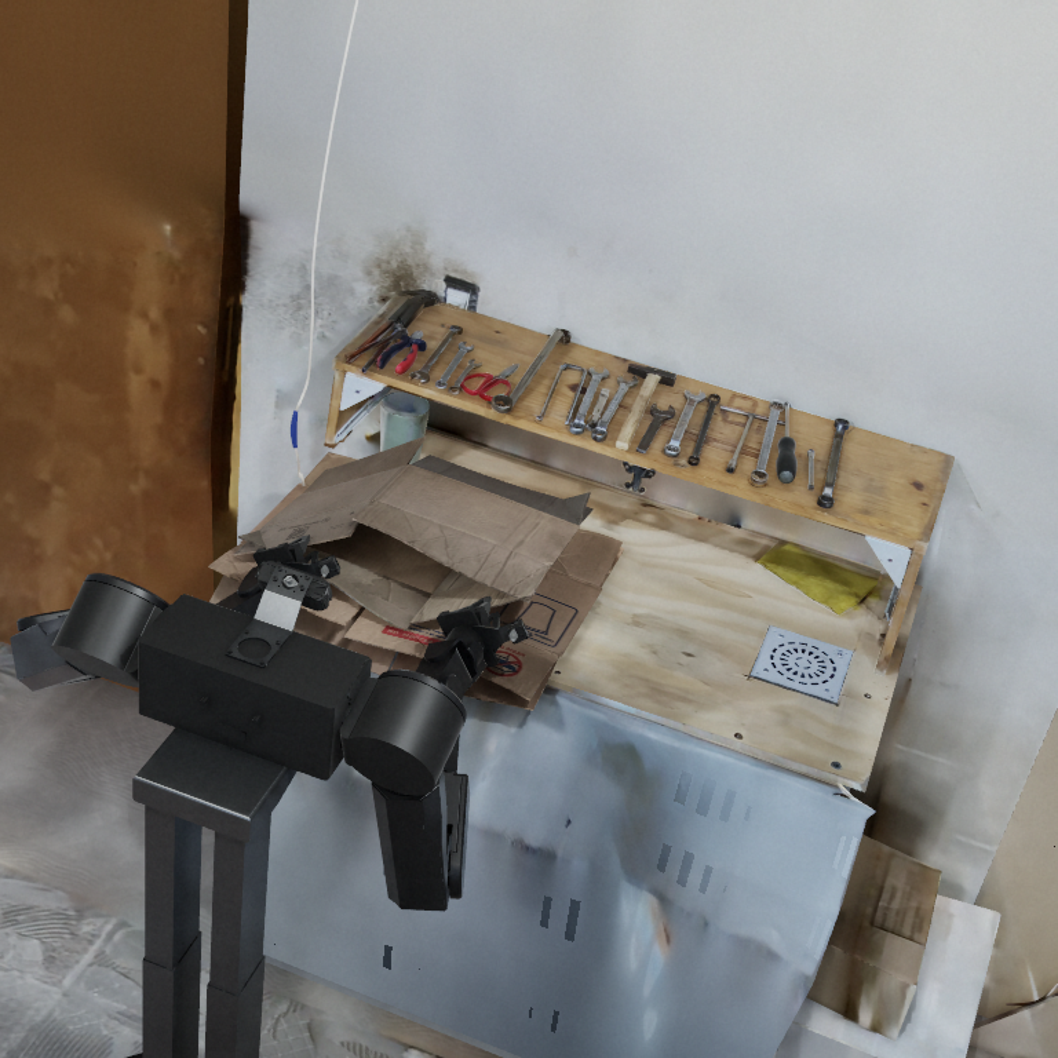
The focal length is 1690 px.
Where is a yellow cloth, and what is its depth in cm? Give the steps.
Pixel: (813, 572)
Opposite edges: (760, 559), (867, 594)
Size in pixels = sqrt((867 - 760)^2 + (594 - 559)^2) = 113 px
Physical size ≈ 20.2 cm
Depth = focal length * physical size / size in pixels = 1690 * 20.2 / 113 = 302.1 cm
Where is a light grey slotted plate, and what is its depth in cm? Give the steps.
Pixel: (776, 652)
Opposite edges: (760, 650), (845, 678)
Size in pixels = sqrt((845 - 760)^2 + (678 - 650)^2) = 89 px
Physical size ≈ 14.9 cm
Depth = focal length * physical size / size in pixels = 1690 * 14.9 / 89 = 282.9 cm
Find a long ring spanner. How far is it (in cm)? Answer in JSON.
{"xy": [509, 401], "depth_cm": 282.1}
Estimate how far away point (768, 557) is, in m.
3.08
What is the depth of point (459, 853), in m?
2.30
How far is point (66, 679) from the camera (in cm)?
226.3
